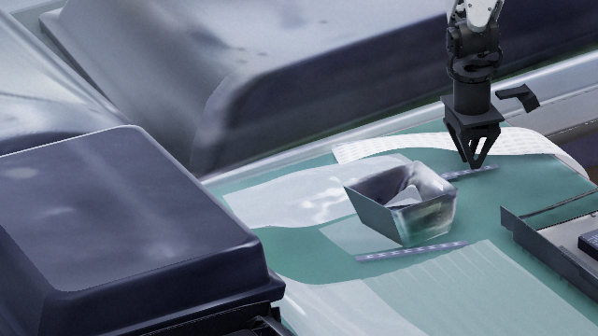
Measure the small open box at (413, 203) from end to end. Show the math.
Real span ≈ 15.2 cm
Edges: (359, 220), (457, 190)
Span in the image = √((457 − 359)² + (220 − 190)²) = 102 px
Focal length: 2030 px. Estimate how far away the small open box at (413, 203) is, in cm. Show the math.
Depth = focal length × real span ÷ span in the image = 2030 × 15.2 ÷ 102 = 302.5 cm
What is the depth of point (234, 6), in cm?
340.1
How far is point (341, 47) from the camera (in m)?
3.248
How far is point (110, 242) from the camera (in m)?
2.698
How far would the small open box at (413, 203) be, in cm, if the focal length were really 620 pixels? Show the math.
Depth = focal length × real span ÷ span in the image = 620 × 15.2 ÷ 102 = 92.4 cm
